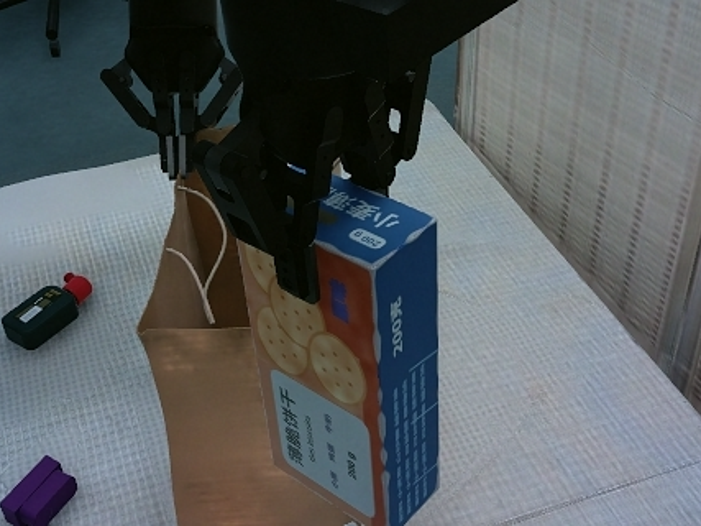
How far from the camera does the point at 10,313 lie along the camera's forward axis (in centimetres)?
108.7

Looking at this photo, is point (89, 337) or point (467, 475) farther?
point (89, 337)

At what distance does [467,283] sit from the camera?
1.141 metres

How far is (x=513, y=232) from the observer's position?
3.977 ft

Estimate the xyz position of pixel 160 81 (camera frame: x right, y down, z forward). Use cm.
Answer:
(-16.0, -15.3, 83.2)

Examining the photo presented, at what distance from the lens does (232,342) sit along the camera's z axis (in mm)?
704

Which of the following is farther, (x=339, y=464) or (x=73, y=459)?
(x=73, y=459)

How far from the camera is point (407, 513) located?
0.563 m

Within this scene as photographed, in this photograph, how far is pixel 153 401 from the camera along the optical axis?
3.332 ft

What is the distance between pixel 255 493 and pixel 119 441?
236 millimetres

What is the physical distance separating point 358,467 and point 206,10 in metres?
0.449

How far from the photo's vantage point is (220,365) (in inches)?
28.14

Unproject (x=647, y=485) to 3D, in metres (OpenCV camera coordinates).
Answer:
(0.274, 0.205, 0.909)

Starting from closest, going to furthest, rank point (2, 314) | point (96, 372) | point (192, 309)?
1. point (192, 309)
2. point (96, 372)
3. point (2, 314)

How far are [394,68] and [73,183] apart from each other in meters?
1.069

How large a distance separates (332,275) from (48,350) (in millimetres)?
704

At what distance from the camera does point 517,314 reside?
1.096m

